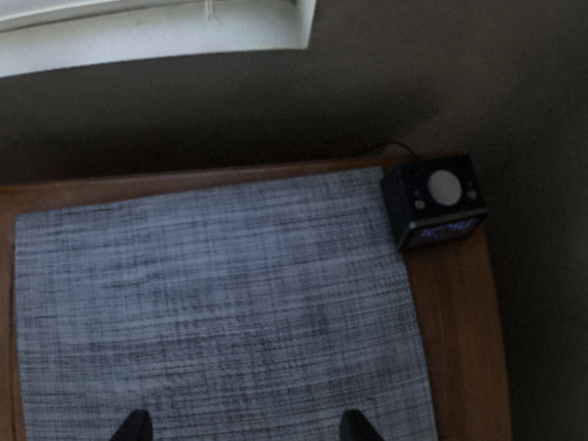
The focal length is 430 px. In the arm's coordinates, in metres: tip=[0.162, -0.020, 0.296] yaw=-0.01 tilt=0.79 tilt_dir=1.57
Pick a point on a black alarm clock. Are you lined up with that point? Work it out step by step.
Black alarm clock: pixel (429, 200)
Going straight down, the gripper lands at: (246, 363)
Error right in the picture ~ 0.187 m
Error up in the picture ~ 0.153 m
Picture right, in the arm's axes = (cos(yaw), sin(yaw)) = (cos(-0.01), sin(-0.01)) = (1.000, -0.010)
Picture up, in the arm's axes = (-sin(yaw), cos(yaw)) = (0.010, 1.000)
Move = error right * picture right + error up * picture up = 0.187 * (1.000, -0.010) + 0.153 * (0.010, 1.000) = (0.189, 0.151) m
Goal = tip + move = (0.162, -0.020) + (0.189, 0.151) = (0.351, 0.131) m
Length of the move = sqrt(0.189**2 + 0.151**2) = 0.242 m
Lined up (within 0.02 m)? 0.242 >= 0.02, so no
